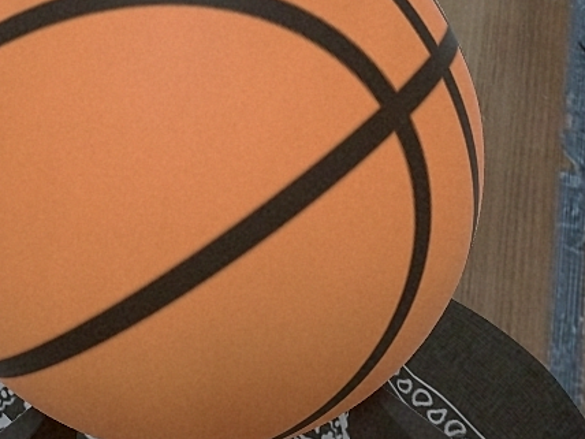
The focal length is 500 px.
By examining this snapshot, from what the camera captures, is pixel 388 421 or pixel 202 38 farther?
pixel 388 421

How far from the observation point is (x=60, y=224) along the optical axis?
0.188 feet

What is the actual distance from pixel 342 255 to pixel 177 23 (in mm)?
34

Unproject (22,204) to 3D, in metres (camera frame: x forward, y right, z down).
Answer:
(0.058, -0.033, -0.002)

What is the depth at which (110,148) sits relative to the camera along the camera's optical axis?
0.056m

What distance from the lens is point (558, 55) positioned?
34.0cm

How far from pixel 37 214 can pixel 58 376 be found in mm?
25

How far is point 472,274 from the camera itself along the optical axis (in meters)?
0.286

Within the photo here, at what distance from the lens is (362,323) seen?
7.1 cm

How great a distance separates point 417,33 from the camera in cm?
7.4

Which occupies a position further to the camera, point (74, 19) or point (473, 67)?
point (473, 67)

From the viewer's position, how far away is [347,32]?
6.5cm

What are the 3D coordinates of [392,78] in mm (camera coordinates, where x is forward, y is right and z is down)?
(68, 12, -18)

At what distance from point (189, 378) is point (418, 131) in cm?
4.5

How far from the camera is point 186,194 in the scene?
0.057 metres

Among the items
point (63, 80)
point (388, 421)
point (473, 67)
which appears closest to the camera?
point (63, 80)

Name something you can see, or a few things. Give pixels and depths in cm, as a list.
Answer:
- orange ball [211, 108]: 5.7 cm
